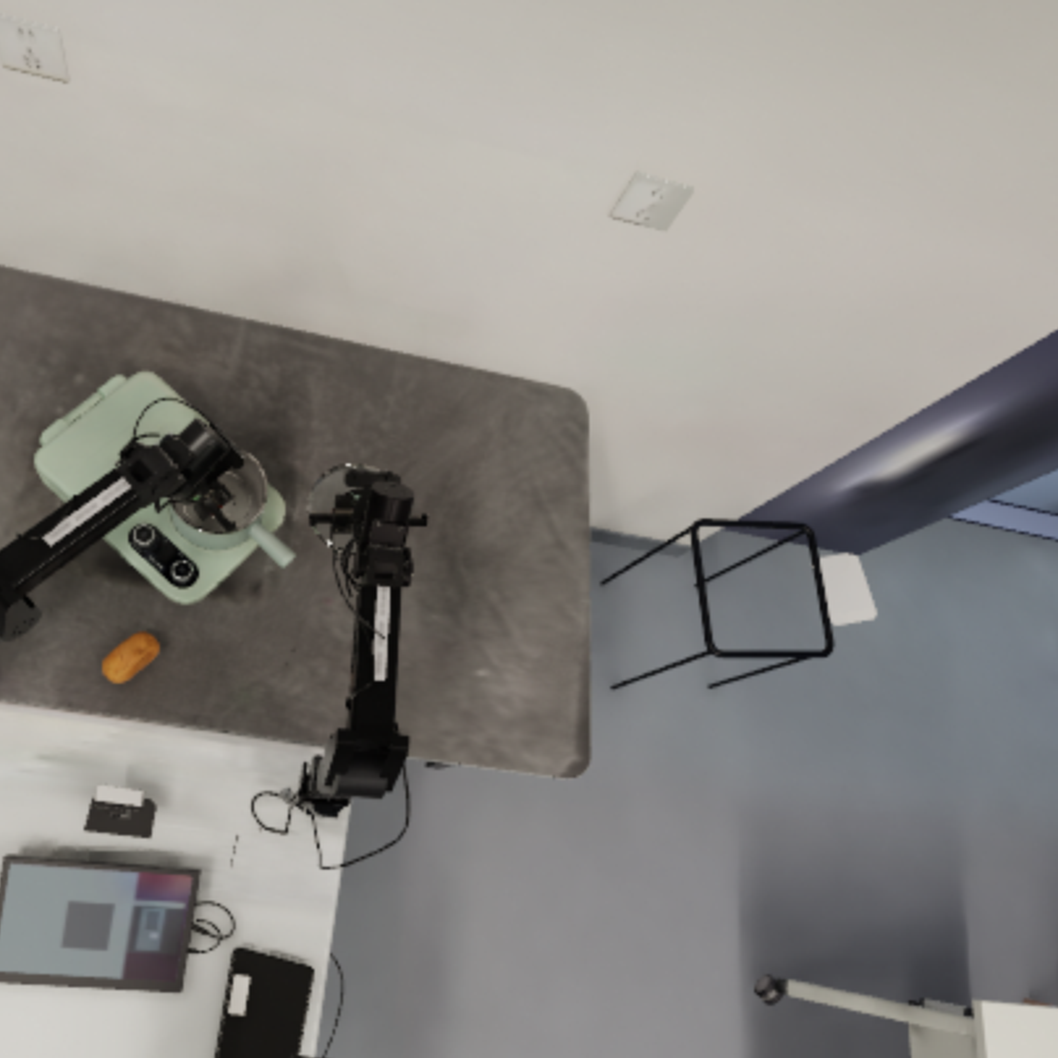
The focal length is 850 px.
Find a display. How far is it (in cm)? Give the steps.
Location: (58, 941)
Edges: (88, 986), (97, 862)
Span in pixels = √((97 - 88)² + (986 - 862)²) = 124 px
True span ≈ 17.4 cm
Distance from the camera = focal length × true span / span in pixels = 850 × 17.4 / 124 = 119.3 cm
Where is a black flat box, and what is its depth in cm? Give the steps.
Location: (271, 993)
Edges: (220, 1021), (303, 1035)
Span in pixels = √((303 - 220)² + (1035 - 1021)²) = 84 px
True span ≈ 12.3 cm
Distance from the camera = focal length × true span / span in pixels = 850 × 12.3 / 84 = 124.5 cm
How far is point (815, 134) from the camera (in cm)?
111.5
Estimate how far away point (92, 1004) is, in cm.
122.8
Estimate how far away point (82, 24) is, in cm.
106.7
